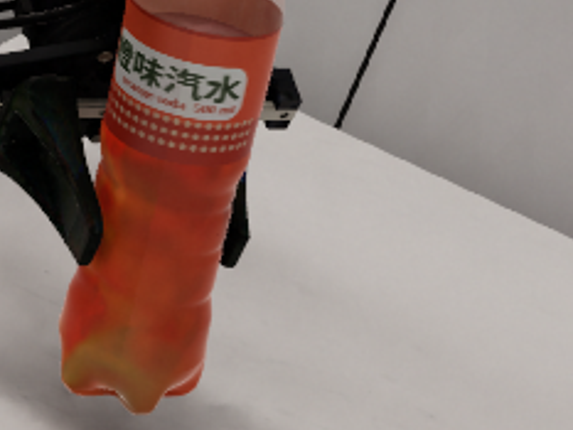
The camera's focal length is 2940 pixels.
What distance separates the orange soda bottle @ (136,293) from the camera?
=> about 1.18 meters
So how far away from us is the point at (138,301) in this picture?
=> about 1.18 meters
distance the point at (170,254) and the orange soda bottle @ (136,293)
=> about 0.02 meters
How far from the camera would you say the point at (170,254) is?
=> about 1.17 meters
